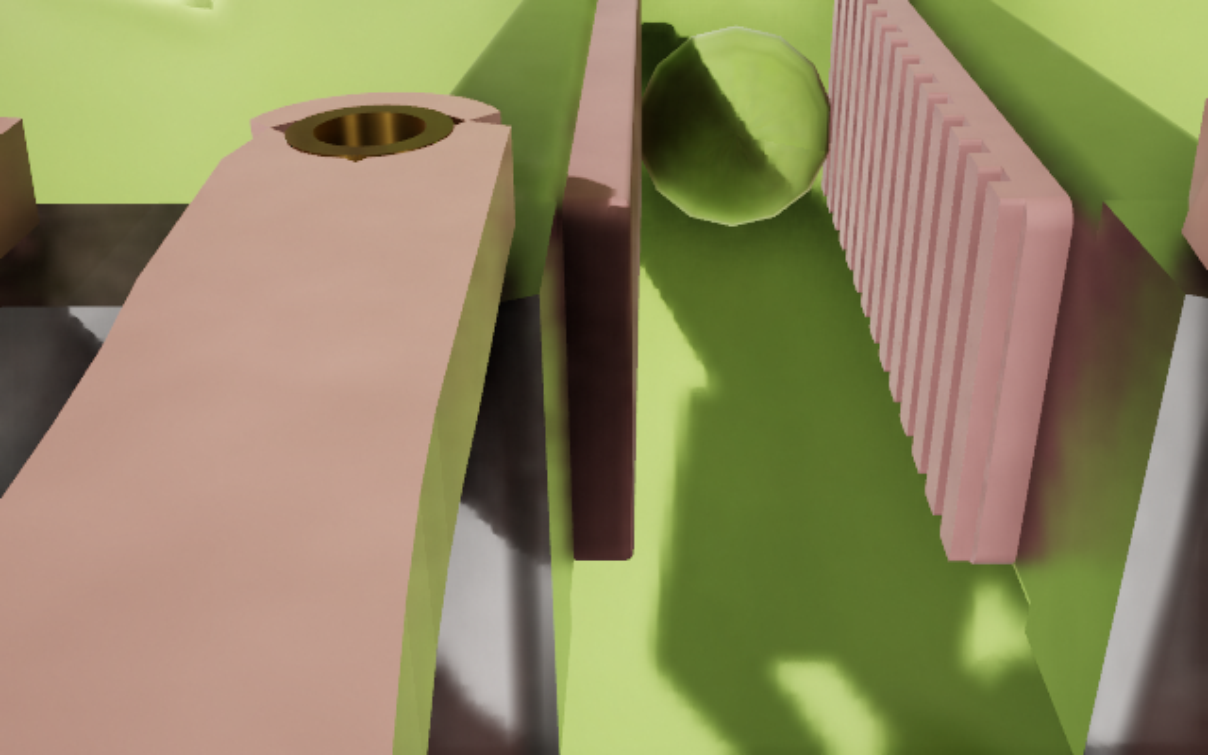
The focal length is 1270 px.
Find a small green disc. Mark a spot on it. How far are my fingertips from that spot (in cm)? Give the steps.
Where the fingertips would meet: pixel (736, 83), depth ≈ 10.7 cm
Small green disc: pixel (716, 140), depth ≈ 10.4 cm
Forward = object depth - fingertip depth = 10.4 - 10.7 = -0.3 cm
Right of the fingertips ≈ -0.2 cm
Down from the fingertips ≈ 0.5 cm
Distance = √(forward² + right² + down²) = √((-0.3)² + (-0.2)² + 0.5²) = 0.6 cm
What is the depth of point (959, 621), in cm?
13.3
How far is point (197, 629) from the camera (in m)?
0.02
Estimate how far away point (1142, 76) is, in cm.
11.8
